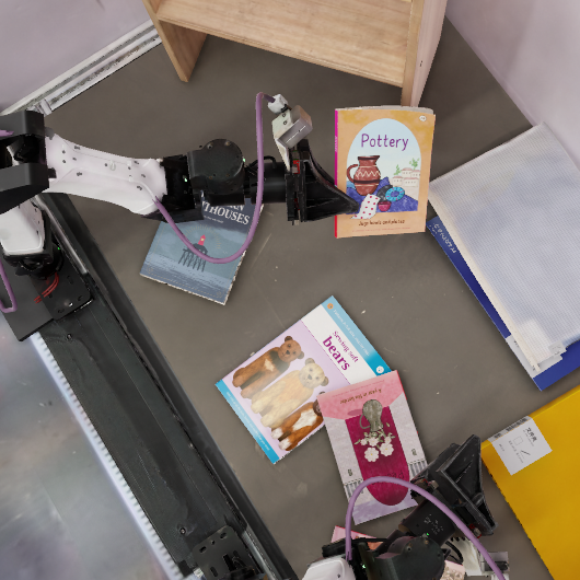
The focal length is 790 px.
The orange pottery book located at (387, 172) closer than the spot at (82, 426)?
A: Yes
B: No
A

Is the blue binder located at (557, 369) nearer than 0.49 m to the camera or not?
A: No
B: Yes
A

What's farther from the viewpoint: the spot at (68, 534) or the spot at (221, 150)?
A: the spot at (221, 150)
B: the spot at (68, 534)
B

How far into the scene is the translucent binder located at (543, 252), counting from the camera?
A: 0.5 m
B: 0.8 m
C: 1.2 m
C

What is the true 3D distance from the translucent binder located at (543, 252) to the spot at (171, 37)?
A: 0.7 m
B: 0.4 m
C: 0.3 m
A

